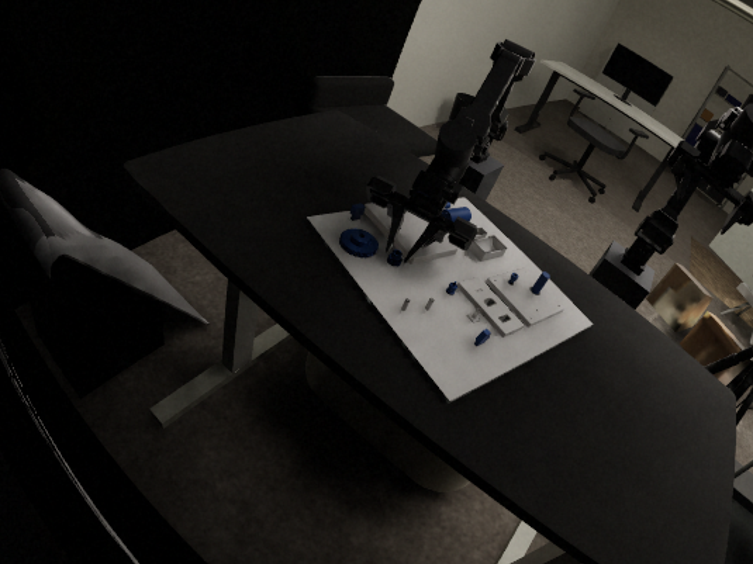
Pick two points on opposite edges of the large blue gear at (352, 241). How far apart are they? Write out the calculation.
True size ≈ 6.0 cm
Opposite edges: (340, 237), (377, 249)
Apparent size = sqrt((377 - 340)^2 + (249 - 237)^2) = 39 px
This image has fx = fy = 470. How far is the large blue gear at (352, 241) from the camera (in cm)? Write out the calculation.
Depth = focal length * true size / apparent size = 470 * 6.0 / 39 = 72.3 cm
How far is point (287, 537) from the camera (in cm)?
109.4
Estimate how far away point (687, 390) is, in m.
0.811
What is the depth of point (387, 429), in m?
1.247
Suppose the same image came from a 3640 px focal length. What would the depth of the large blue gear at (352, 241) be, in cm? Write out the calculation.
Depth = focal length * true size / apparent size = 3640 * 6.0 / 39 = 560.0 cm
